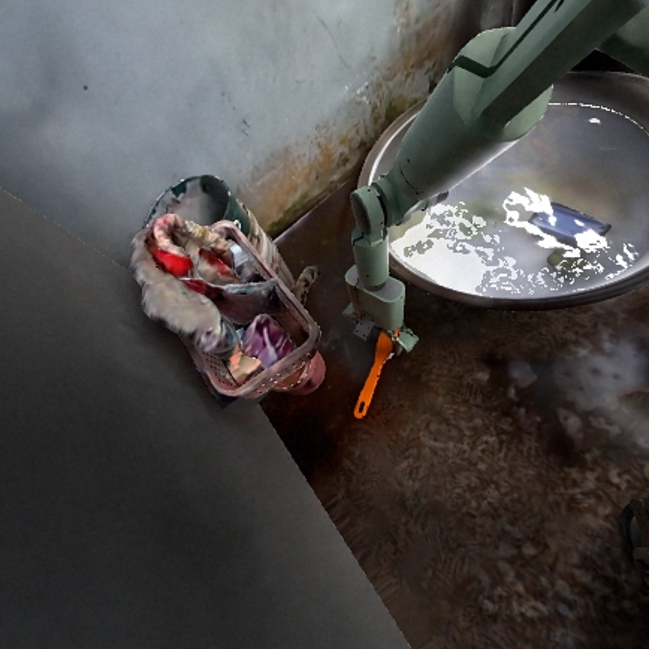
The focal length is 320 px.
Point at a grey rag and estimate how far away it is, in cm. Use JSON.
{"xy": [162, 286], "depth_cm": 34.1}
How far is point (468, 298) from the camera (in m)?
0.505
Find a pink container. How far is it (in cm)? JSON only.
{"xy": [311, 383], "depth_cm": 63.9}
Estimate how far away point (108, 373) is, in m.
0.261
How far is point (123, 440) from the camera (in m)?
0.223
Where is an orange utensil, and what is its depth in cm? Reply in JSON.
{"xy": [385, 355], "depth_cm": 63.6}
